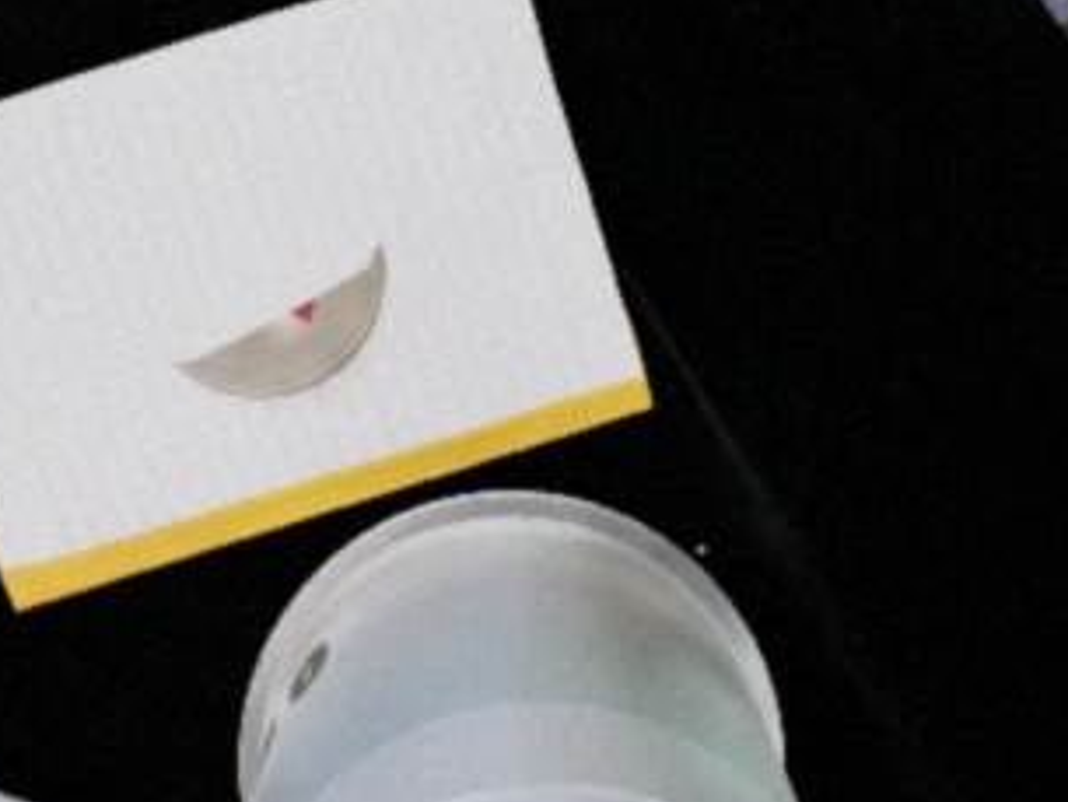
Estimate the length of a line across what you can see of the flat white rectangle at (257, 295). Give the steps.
Physical size ≈ 14.7 cm
Endpoints: (176, 42), (327, 510)
Size in pixels = √((327 − 176)² + (510 − 42)²) = 492 px
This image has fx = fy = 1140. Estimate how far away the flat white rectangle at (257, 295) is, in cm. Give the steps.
Distance = focal length × physical size ÷ size in pixels = 1140 × 14.7 ÷ 492 = 34.1 cm
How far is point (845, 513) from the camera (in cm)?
36.3
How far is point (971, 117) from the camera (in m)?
0.36
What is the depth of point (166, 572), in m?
0.36
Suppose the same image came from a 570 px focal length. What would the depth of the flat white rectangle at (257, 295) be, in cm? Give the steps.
Distance = focal length × physical size ÷ size in pixels = 570 × 14.7 ÷ 492 = 17.0 cm
